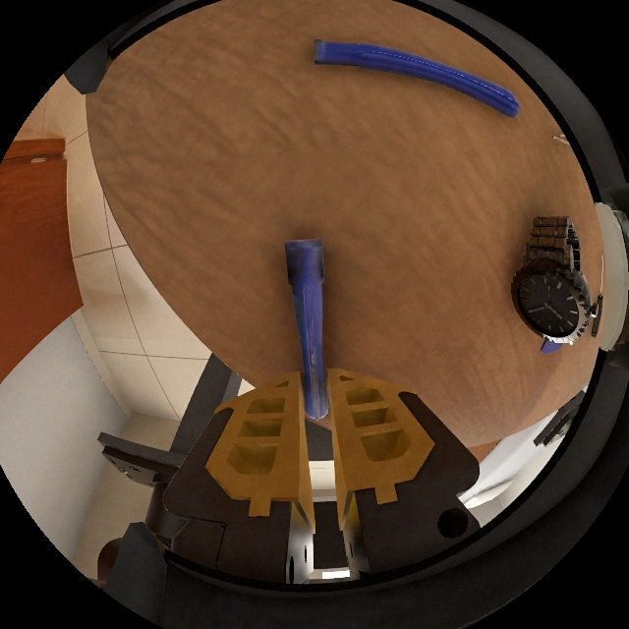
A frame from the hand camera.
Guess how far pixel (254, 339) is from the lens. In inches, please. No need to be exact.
Approximately 4 in.
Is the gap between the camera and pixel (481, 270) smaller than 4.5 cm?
No.
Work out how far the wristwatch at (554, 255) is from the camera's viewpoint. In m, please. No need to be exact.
Approximately 0.06 m.
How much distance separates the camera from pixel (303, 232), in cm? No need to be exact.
Approximately 8 cm.
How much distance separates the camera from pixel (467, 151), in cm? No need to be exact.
Approximately 6 cm.
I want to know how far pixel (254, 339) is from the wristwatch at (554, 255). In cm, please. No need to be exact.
Approximately 13 cm.
